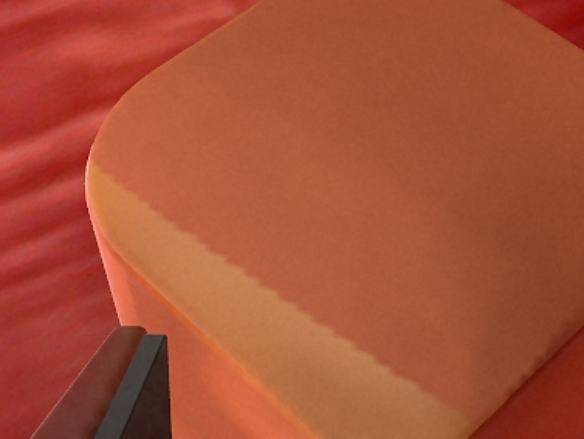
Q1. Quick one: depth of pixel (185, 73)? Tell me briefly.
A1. 22.5 centimeters, roughly.

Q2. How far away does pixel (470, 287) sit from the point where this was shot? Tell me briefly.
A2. 19.3 centimeters or so.

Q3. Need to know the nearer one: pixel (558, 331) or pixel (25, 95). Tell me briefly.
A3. Pixel (558, 331) is nearer the lens.

